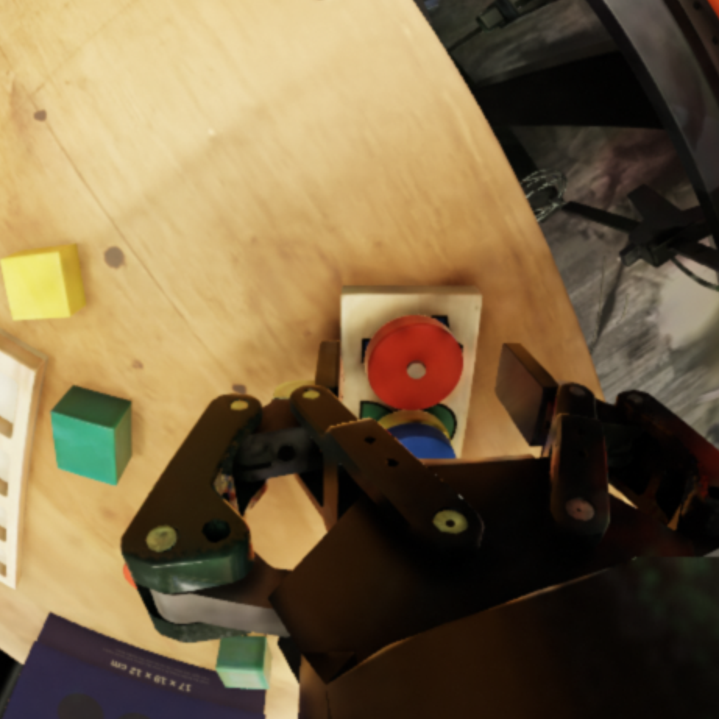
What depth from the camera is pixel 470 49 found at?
84.5 centimetres

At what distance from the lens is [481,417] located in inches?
8.26

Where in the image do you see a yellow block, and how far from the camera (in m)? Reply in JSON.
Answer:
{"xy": [41, 273], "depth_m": 0.152}

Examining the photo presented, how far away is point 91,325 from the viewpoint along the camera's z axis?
0.180m

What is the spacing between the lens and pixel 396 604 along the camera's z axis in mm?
65

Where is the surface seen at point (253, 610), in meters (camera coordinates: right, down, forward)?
(-0.018, 0.043, 0.071)

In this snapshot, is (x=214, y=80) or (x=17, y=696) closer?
(x=214, y=80)

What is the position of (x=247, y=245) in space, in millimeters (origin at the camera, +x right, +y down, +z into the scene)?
(-42, -43, 170)

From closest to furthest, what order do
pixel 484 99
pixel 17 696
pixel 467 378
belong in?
1. pixel 467 378
2. pixel 17 696
3. pixel 484 99

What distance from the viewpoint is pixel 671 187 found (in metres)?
0.991

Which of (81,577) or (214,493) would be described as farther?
(81,577)

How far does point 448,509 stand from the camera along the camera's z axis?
77 millimetres

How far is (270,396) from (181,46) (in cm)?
14.7

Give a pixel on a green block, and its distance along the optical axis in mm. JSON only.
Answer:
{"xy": [86, 418], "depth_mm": 175}

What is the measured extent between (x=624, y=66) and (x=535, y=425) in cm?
39.2

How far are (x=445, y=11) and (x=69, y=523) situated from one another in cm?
108.6

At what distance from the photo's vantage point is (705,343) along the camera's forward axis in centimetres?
120.6

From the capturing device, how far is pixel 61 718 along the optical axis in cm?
21.4

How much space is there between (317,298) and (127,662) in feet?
1.069

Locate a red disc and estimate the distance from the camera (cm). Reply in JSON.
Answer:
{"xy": [389, 365], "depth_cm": 17.0}
